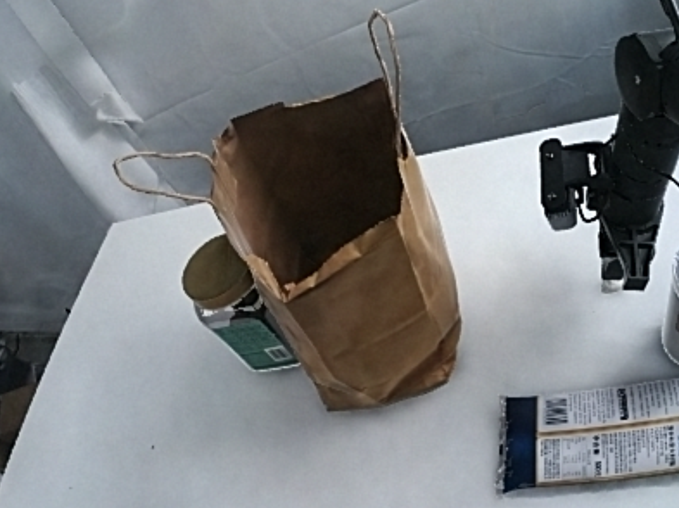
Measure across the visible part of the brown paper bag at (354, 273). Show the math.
Real size ≈ 33.7 cm
Endpoints: (259, 109), (424, 393)
Size in the image = sqrt((424 - 259)^2 + (393 - 109)^2) = 328 px
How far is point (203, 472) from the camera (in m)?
0.57
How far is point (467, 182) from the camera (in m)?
0.72
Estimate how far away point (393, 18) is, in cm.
85.1
